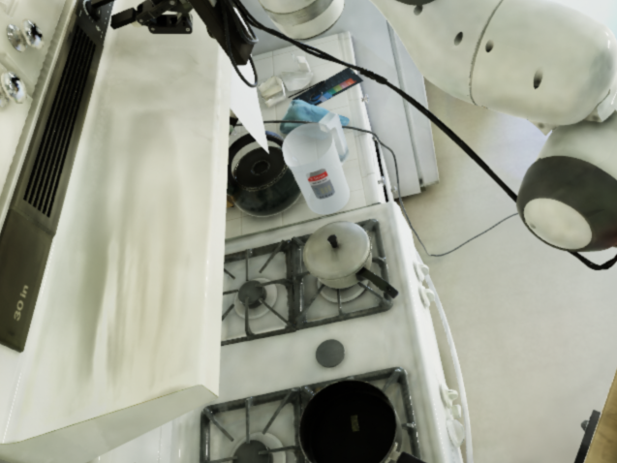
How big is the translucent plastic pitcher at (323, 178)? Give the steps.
Physical span ≈ 23.1 cm
Edges: (307, 123), (333, 212)
Apparent span = sqrt((333 - 307)^2 + (212 - 123)^2) = 93 px
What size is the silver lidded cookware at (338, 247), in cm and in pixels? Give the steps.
Physical span ≈ 16.0 cm
Edges: (312, 275), (360, 226)
Apparent span = sqrt((360 - 312)^2 + (275 - 226)^2) = 69 px
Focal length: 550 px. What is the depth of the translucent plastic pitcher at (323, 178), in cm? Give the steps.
Distance from the camera = focal length * physical span / apparent span = 550 * 23.1 / 93 = 136.6 cm
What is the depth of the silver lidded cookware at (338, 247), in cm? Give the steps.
Distance from the camera = focal length * physical span / apparent span = 550 * 16.0 / 69 = 127.5 cm
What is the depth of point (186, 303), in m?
0.56
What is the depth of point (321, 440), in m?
1.10
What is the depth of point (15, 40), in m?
0.60
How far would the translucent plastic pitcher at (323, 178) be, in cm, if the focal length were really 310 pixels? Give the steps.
Distance from the camera = focal length * physical span / apparent span = 310 * 23.1 / 93 = 77.0 cm
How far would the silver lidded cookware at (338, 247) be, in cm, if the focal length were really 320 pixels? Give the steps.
Distance from the camera = focal length * physical span / apparent span = 320 * 16.0 / 69 = 74.2 cm
